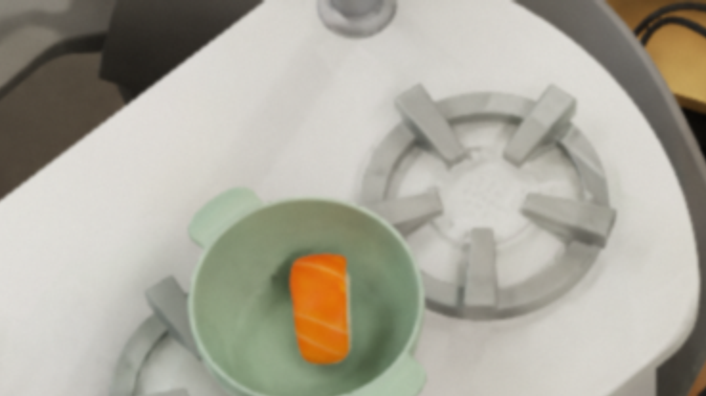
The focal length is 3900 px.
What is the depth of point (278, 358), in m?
1.99
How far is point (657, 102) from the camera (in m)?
2.21
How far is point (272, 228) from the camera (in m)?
1.99
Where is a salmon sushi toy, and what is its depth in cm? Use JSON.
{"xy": [310, 301], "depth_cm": 196.4}
